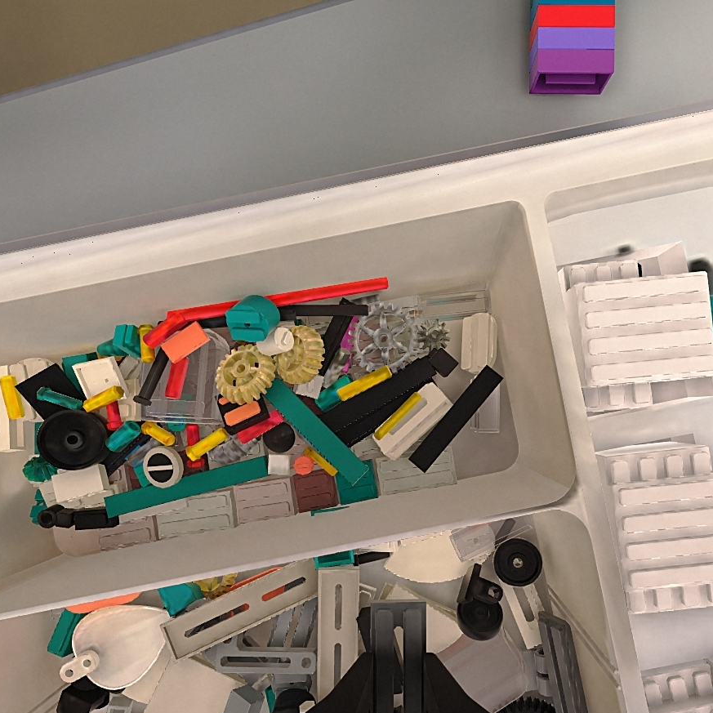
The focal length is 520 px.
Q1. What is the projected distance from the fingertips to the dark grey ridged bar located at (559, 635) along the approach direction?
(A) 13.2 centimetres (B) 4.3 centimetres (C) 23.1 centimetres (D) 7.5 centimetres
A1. B

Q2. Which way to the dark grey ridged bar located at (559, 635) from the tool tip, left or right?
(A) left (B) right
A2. B

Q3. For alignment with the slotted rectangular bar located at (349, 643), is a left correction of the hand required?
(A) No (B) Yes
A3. B

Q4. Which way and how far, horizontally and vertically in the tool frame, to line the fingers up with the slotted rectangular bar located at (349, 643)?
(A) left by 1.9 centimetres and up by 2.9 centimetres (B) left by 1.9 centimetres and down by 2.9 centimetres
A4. B

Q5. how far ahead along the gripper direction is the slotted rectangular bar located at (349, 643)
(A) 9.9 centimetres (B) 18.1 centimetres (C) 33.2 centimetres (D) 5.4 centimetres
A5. D

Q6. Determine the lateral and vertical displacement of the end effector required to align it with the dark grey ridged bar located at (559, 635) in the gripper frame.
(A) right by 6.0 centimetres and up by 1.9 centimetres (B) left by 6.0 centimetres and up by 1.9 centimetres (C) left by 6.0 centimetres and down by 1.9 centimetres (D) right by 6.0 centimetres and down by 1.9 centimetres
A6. D

